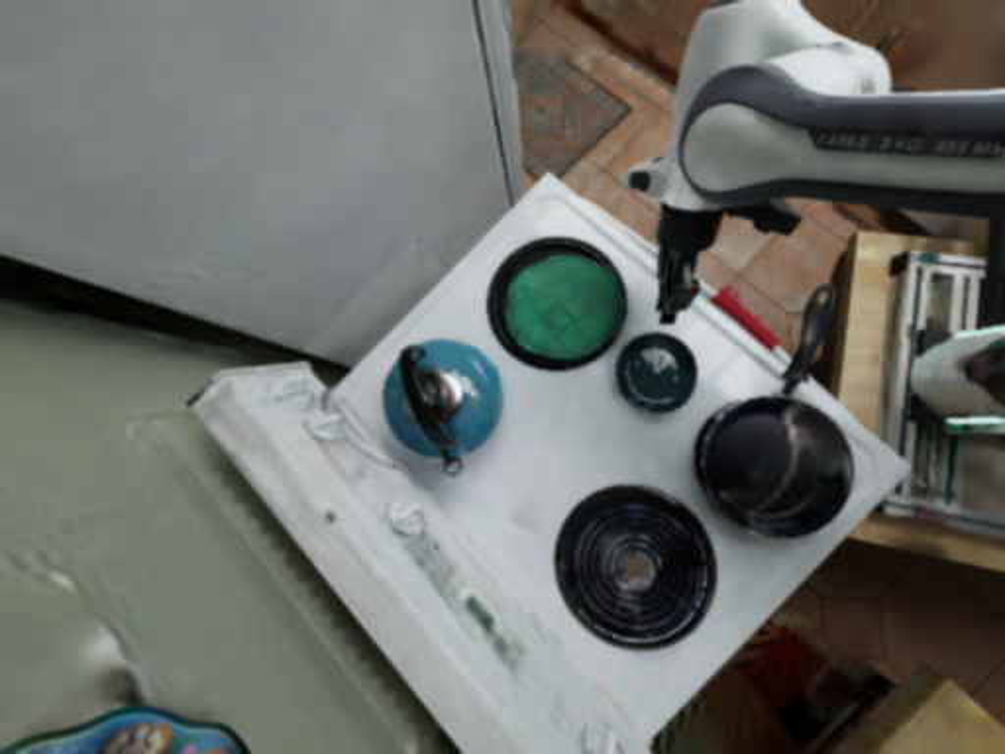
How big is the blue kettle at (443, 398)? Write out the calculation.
True size ≈ 19.1 cm
Edge pixels: (410, 453), (475, 347)
Size in pixels = sqrt((475 - 410)^2 + (453 - 347)^2) = 124 px
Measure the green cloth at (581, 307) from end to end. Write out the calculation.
True size ≈ 20.2 cm
Edge pixels: (504, 307), (623, 307)
Size in pixels = 623 - 504 = 119 px
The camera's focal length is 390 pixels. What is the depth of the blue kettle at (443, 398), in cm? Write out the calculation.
Distance = focal length * true size / size in pixels = 390 * 19.1 / 124 = 60.1 cm
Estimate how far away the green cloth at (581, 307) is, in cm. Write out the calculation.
Distance = focal length * true size / size in pixels = 390 * 20.2 / 119 = 66.2 cm
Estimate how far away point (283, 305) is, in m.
0.79
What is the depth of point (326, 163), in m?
0.64
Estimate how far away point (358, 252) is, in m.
0.84
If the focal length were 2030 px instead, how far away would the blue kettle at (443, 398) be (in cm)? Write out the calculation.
Distance = focal length * true size / size in pixels = 2030 * 19.1 / 124 = 312.7 cm
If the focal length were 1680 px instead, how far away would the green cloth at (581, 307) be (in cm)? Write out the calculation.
Distance = focal length * true size / size in pixels = 1680 * 20.2 / 119 = 285.2 cm
